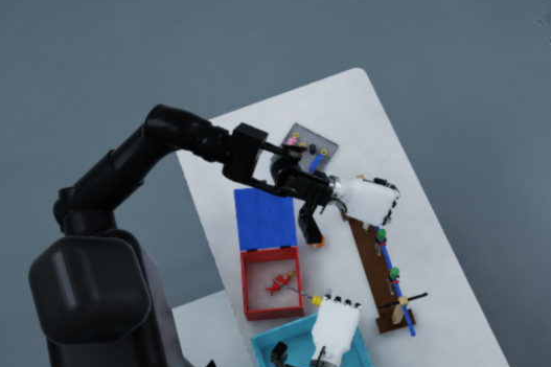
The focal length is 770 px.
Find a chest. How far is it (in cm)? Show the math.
Pixel: (265, 230)
Edge pixels: (240, 255), (297, 250)
Size in pixels = √((297 − 240)² + (255 − 250)²) = 57 px
Physical size ≈ 13.0 cm
Distance from the camera = focal length × physical size ÷ size in pixels = 770 × 13.0 ÷ 57 = 175.6 cm
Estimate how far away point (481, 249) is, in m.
2.56
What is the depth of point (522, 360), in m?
2.41
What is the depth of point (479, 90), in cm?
278.5
